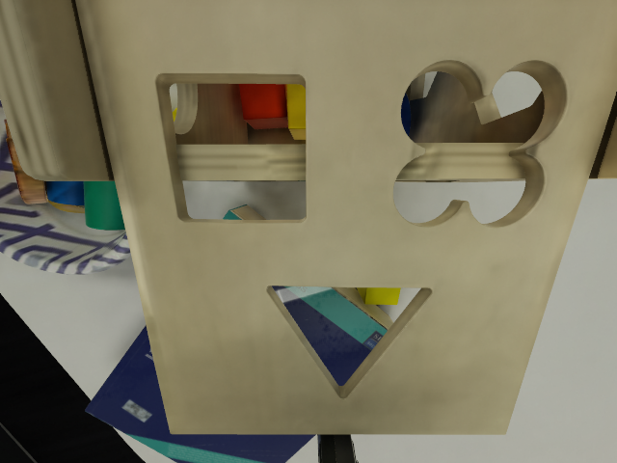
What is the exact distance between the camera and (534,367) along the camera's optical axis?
226 millimetres

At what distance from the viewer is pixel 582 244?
19.1 cm

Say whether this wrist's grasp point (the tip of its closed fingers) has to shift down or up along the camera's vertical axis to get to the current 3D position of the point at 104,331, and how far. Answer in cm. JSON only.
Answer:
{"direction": "down", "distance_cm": 2.4}

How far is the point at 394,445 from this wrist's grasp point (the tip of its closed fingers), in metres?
0.264

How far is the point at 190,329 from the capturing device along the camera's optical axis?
6.3 cm

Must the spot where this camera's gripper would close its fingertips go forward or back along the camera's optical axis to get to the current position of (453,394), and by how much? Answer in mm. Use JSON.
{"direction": "back", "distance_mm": 30}

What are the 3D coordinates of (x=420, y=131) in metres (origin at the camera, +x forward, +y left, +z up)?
(0.130, -0.072, 0.064)

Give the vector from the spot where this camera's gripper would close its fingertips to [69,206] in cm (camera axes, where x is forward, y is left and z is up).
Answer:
(7.4, 21.6, 10.4)

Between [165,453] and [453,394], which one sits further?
[165,453]

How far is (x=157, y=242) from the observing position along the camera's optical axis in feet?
0.184

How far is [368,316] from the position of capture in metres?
0.160

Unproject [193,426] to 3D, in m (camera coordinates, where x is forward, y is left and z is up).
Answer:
(0.073, 0.042, -0.071)

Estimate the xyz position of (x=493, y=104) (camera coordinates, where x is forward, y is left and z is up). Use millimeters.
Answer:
(87, -80, 55)

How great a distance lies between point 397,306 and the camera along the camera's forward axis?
20.8 centimetres

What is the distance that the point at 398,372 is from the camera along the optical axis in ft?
0.218

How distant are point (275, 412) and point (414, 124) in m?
0.174

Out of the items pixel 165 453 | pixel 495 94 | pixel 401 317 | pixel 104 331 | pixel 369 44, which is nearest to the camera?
pixel 369 44

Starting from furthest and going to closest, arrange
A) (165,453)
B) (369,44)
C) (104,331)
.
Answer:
(104,331)
(165,453)
(369,44)

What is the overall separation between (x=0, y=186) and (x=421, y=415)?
316 mm

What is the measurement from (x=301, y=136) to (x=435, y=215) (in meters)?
0.139

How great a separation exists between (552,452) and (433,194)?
38.3 centimetres

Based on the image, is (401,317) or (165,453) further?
(165,453)

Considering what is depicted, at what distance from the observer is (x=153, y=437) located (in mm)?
191

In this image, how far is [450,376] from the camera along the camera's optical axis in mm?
67

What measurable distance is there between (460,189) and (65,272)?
336 mm

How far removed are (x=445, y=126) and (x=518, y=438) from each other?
395 millimetres

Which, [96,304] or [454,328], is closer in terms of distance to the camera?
[454,328]
